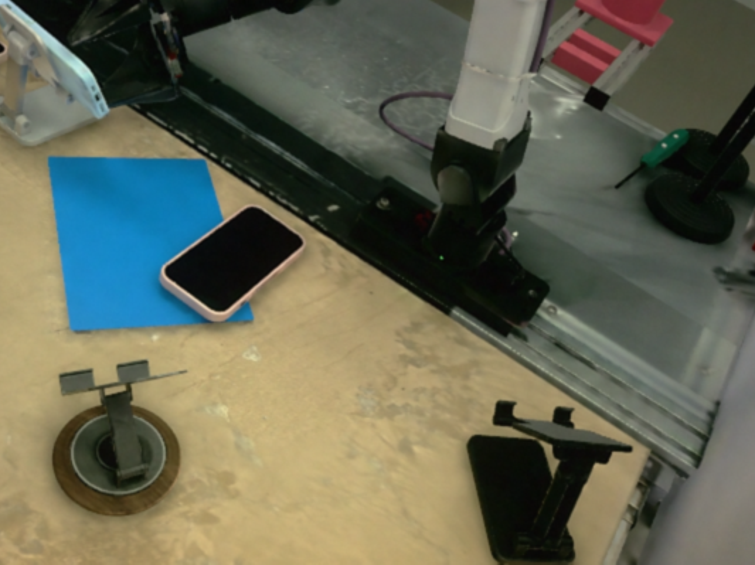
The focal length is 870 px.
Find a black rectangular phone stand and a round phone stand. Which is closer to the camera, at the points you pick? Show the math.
Black rectangular phone stand: at (526, 483), depth ≈ 73.6 cm
Round phone stand: at (119, 477), depth ≈ 62.6 cm
Comparison: 62.6 < 73.6
Answer: round phone stand
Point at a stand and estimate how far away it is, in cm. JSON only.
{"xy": [711, 215], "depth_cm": 105.7}
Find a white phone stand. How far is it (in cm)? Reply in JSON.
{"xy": [46, 121], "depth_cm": 89.0}
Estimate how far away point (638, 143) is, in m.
1.167
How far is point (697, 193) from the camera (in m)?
1.057
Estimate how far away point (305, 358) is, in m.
0.777
